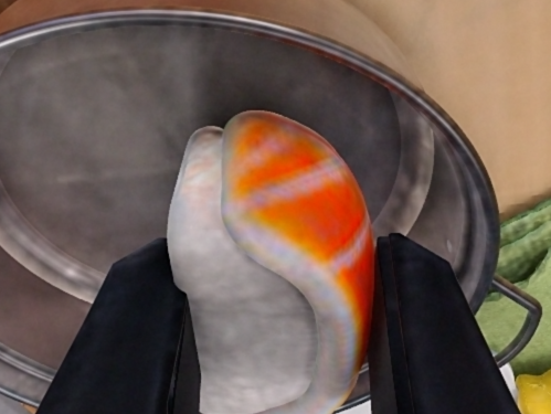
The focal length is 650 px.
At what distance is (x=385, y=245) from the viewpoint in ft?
0.328

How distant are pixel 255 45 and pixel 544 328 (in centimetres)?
10.1

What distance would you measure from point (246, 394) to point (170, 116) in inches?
2.00

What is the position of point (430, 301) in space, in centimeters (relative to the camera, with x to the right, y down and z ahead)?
(2.1, 1.3, 9.0)

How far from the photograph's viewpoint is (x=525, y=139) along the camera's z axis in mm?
126

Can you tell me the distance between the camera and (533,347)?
0.164 meters

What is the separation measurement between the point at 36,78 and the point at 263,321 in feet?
0.185

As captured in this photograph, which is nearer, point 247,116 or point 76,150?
point 247,116

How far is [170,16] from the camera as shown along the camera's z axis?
0.072 meters

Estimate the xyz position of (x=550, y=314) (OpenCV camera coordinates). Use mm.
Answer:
(64, 25, 153)

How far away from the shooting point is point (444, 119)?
8.3cm

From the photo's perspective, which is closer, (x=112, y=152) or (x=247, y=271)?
(x=247, y=271)

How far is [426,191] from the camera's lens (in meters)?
0.127

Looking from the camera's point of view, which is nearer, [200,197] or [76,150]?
[200,197]

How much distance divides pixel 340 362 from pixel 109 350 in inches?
1.33

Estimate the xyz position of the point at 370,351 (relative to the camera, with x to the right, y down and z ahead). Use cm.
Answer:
(1.6, 2.4, 10.8)

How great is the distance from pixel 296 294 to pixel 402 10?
0.050 m

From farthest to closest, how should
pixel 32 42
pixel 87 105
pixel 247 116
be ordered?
pixel 87 105 > pixel 247 116 > pixel 32 42

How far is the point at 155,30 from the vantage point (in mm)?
106

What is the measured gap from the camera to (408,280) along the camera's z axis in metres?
0.093

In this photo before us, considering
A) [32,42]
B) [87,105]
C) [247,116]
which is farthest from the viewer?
[87,105]

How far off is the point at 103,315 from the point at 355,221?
1.48 inches

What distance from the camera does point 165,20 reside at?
2.84 inches
